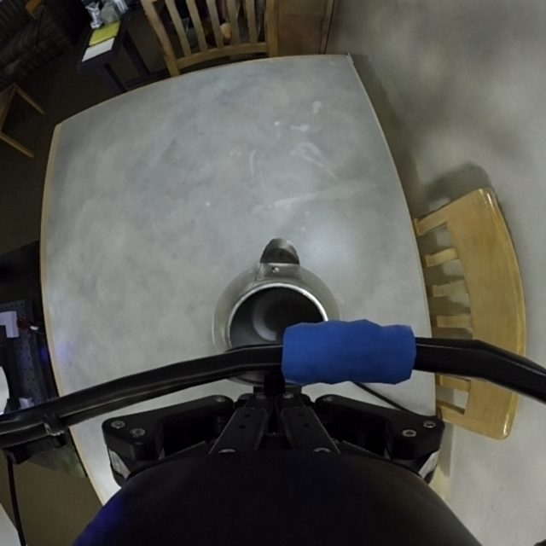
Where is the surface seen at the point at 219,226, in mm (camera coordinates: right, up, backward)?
(-89, 77, -442)

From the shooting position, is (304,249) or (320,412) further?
(304,249)

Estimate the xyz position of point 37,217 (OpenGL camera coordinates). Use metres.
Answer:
(-1.498, 0.355, -1.238)

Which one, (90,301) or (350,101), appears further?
(350,101)

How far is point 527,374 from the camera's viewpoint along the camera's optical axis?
28 millimetres

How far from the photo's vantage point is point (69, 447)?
0.421 m

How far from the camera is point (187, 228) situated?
1.450 ft

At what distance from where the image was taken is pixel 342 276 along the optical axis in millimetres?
432

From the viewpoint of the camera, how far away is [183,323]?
0.427 metres

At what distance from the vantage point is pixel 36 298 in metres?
0.456

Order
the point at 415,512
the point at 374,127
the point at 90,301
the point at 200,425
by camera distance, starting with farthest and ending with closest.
the point at 374,127 → the point at 90,301 → the point at 200,425 → the point at 415,512

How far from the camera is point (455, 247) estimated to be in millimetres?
395

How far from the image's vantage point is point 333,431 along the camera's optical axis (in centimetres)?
10.4

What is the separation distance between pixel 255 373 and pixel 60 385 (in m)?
0.539

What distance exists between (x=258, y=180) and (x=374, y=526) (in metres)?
0.471

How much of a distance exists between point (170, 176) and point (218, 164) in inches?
3.67

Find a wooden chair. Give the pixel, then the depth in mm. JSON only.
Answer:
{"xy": [483, 246], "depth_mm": 335}

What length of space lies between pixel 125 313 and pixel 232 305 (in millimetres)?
309
